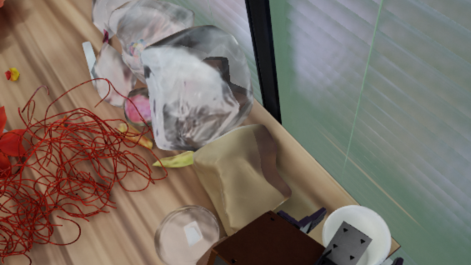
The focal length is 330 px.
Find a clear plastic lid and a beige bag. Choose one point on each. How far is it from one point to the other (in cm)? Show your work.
Clear plastic lid: pixel (174, 238), depth: about 45.3 cm
Beige bag: pixel (243, 169), depth: about 42.4 cm
Gap in the image plane: about 13.5 cm
Depth gap = 45.3 - 42.4 = 2.9 cm
Total distance = sqrt(gap in the image plane^2 + depth gap^2) = sqrt(13.5^2 + 2.9^2) = 13.8 cm
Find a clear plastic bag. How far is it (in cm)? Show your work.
Pixel: (210, 88)
Edges: (149, 96), (251, 80)
Size in pixels = sqrt((251 - 149)^2 + (96 - 80)^2) = 103 px
True size: about 15.3 cm
Distance from the camera = focal length * true size / size in pixels = 330 * 15.3 / 103 = 49.0 cm
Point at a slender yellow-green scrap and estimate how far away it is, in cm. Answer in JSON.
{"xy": [172, 161], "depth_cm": 50.0}
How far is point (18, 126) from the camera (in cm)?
57.3
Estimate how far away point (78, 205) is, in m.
0.49
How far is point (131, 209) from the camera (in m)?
0.48
